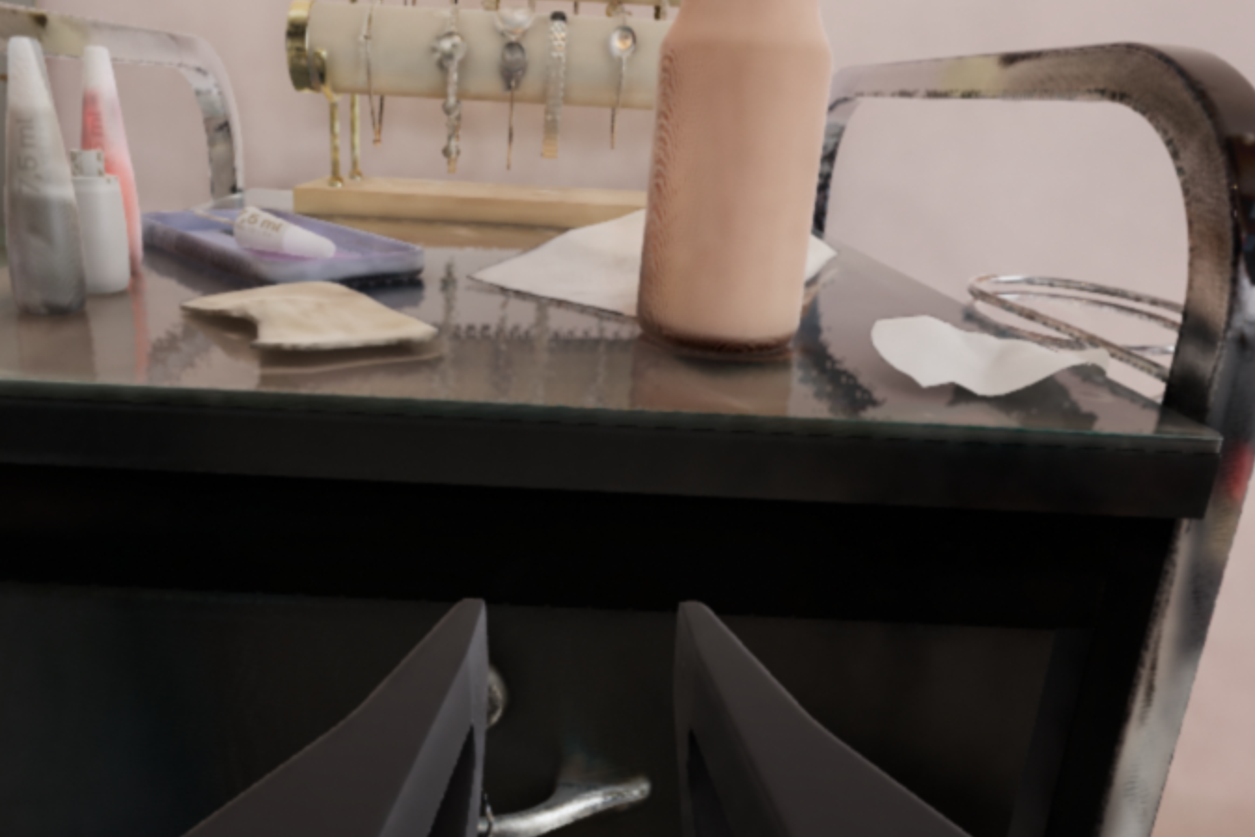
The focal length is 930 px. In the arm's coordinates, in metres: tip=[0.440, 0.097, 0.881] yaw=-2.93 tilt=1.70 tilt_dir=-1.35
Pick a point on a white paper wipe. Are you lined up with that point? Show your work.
White paper wipe: at (965, 360)
Spot straight below the gripper: below the image
Error right in the image ≈ 0.117 m
Error up in the image ≈ 0.174 m
Image right, in the arm's axes = (cos(yaw), sin(yaw)) = (cos(-2.93), sin(-2.93)) = (-0.978, -0.210)
Image up, in the arm's axes = (-sin(yaw), cos(yaw)) = (0.210, -0.978)
Move = error right * image right + error up * image up = 0.117 * (-0.978, -0.210) + 0.174 * (0.210, -0.978) = (-0.078, -0.195) m
Goal = tip + move = (0.440, 0.097) + (-0.078, -0.195) = (0.362, -0.098) m
Length of the move = sqrt((-0.078)^2 + (-0.195)^2) = 0.210 m
Lined up (within 0.02 m)? 0.210 >= 0.02, so no
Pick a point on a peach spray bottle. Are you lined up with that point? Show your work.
Peach spray bottle: at (730, 217)
Spot straight below the gripper: below the image
Error right in the image ≈ 0.046 m
Error up in the image ≈ 0.194 m
Image right, in the arm's axes = (cos(yaw), sin(yaw)) = (cos(-2.93), sin(-2.93)) = (-0.978, -0.210)
Image up, in the arm's axes = (-sin(yaw), cos(yaw)) = (0.210, -0.978)
Move = error right * image right + error up * image up = 0.046 * (-0.978, -0.210) + 0.194 * (0.210, -0.978) = (-0.004, -0.199) m
Goal = tip + move = (0.440, 0.097) + (-0.004, -0.199) = (0.436, -0.102) m
Length of the move = sqrt((-0.004)^2 + (-0.199)^2) = 0.199 m
Lined up (within 0.02 m)? 0.199 >= 0.02, so no
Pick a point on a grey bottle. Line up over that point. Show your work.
Grey bottle: at (36, 224)
Spot straight below the gripper: below the image
Error right in the image ≈ -0.176 m
Error up in the image ≈ 0.193 m
Image right, in the arm's axes = (cos(yaw), sin(yaw)) = (cos(-2.93), sin(-2.93)) = (-0.978, -0.210)
Image up, in the arm's axes = (-sin(yaw), cos(yaw)) = (0.210, -0.978)
Move = error right * image right + error up * image up = -0.176 * (-0.978, -0.210) + 0.193 * (0.210, -0.978) = (0.213, -0.152) m
Goal = tip + move = (0.440, 0.097) + (0.213, -0.152) = (0.653, -0.055) m
Length of the move = sqrt(0.213^2 + (-0.152)^2) = 0.262 m
Already lined up (within 0.02 m)? 0.262 >= 0.02, so no
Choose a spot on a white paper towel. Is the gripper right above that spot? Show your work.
White paper towel: at (573, 269)
Spot straight below the gripper: below the image
Error right in the image ≈ -0.003 m
Error up in the image ≈ 0.301 m
Image right, in the arm's axes = (cos(yaw), sin(yaw)) = (cos(-2.93), sin(-2.93)) = (-0.978, -0.210)
Image up, in the arm's axes = (-sin(yaw), cos(yaw)) = (0.210, -0.978)
Move = error right * image right + error up * image up = -0.003 * (-0.978, -0.210) + 0.301 * (0.210, -0.978) = (0.066, -0.294) m
Goal = tip + move = (0.440, 0.097) + (0.066, -0.294) = (0.506, -0.197) m
Length of the move = sqrt(0.066^2 + (-0.294)^2) = 0.301 m
Lined up (within 0.02 m)? 0.301 >= 0.02, so no
